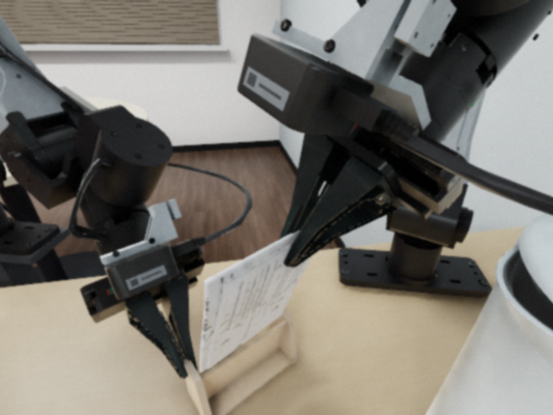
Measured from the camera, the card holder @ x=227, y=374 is 28.8 centimetres away.
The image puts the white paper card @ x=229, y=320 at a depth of 20.2 centimetres.
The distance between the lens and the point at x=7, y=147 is 29.4 centimetres.
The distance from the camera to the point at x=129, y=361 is 33.3 centimetres.
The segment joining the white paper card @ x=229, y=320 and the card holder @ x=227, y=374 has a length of 11.9 centimetres.
